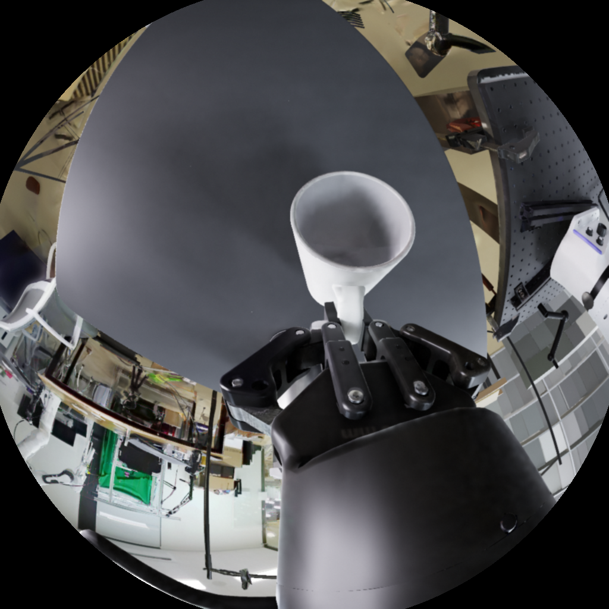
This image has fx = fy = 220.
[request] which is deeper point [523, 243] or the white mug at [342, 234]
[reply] Point [523, 243].
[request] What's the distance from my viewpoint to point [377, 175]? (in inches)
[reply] Approx. 8.2 inches.
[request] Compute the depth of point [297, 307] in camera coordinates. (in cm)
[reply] Approx. 34.3 centimeters.
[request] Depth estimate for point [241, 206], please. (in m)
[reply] Approx. 0.226 meters.
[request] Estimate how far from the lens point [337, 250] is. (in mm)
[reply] Approx. 246 millimeters.
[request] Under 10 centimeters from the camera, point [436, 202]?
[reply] No.
